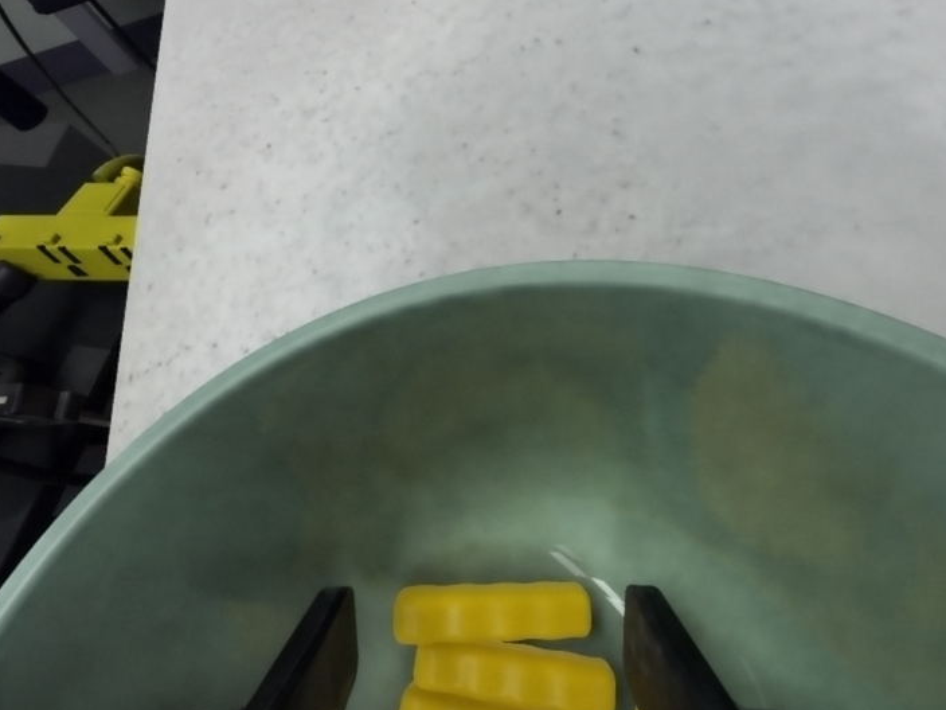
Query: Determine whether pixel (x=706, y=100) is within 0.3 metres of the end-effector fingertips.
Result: Yep
